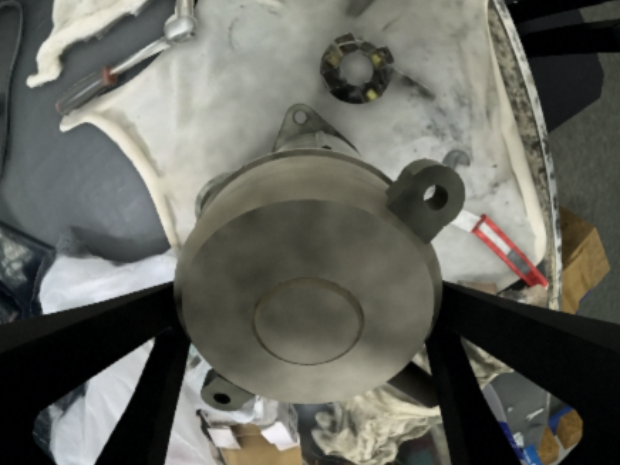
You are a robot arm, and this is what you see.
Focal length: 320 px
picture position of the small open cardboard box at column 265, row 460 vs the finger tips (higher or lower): lower
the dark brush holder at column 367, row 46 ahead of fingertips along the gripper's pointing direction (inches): 6.7
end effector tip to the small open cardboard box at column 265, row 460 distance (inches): 13.0
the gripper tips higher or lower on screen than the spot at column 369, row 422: higher
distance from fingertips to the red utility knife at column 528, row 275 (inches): 11.7
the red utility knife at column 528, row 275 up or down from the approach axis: down
